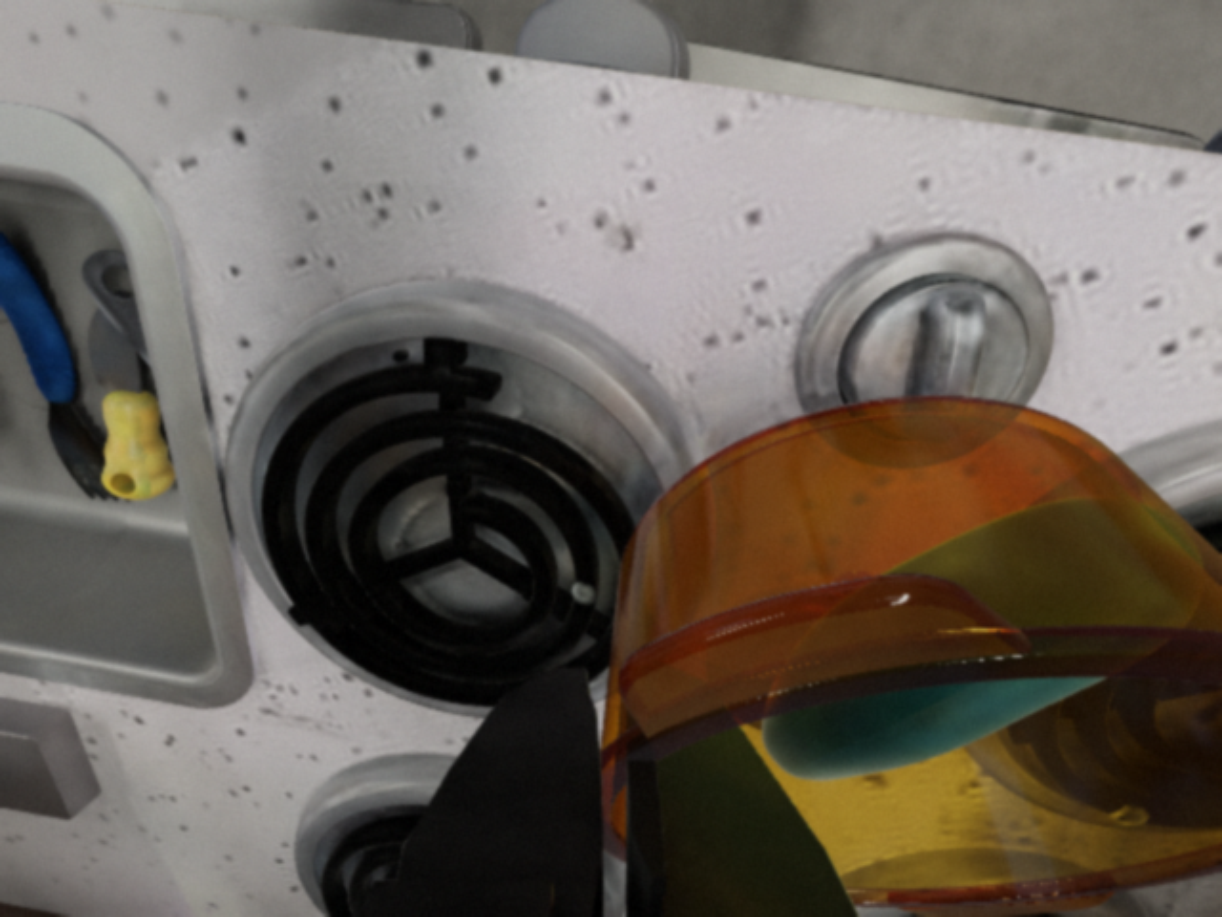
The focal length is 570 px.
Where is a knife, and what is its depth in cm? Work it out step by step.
Pixel: (128, 423)
Edges: (124, 336), (140, 500)
Size in the image = √((140 − 124)² + (500 − 336)²) = 165 px
Actual size ≈ 6.5 cm
Distance = focal length × actual size / size in the image = 570 × 6.5 / 165 = 22.5 cm
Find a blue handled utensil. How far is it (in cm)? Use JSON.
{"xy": [67, 432], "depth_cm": 23.7}
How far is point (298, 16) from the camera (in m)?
0.23
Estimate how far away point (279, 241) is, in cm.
13.6
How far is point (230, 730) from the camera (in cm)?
21.5
